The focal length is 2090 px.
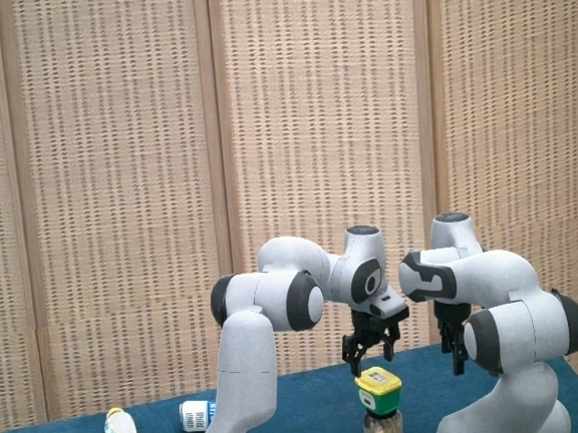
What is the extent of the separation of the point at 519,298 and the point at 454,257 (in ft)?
1.14

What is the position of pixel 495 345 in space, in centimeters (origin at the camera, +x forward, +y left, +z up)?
(363.2, -35.8, -22.4)

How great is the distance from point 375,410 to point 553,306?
89.7 cm

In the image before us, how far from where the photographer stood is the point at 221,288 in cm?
393.1

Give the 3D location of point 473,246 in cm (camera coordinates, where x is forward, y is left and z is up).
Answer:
(404.7, -35.7, -5.7)

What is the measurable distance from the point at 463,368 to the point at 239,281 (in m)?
0.55

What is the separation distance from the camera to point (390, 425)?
4499 millimetres

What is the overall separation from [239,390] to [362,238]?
1.989 ft

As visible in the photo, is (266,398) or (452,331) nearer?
(266,398)

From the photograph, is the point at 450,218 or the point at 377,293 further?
the point at 377,293

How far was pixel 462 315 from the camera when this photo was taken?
13.681 feet

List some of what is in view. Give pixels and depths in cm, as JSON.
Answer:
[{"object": "green box", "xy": [378, 393], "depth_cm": 444.8}]

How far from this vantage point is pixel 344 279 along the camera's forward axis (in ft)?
13.94

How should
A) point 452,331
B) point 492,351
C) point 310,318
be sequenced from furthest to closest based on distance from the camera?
point 452,331, point 310,318, point 492,351

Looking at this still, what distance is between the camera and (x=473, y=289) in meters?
3.80

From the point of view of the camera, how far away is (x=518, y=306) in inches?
144.39

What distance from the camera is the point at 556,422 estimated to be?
3.92 metres

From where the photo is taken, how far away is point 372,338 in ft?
14.51
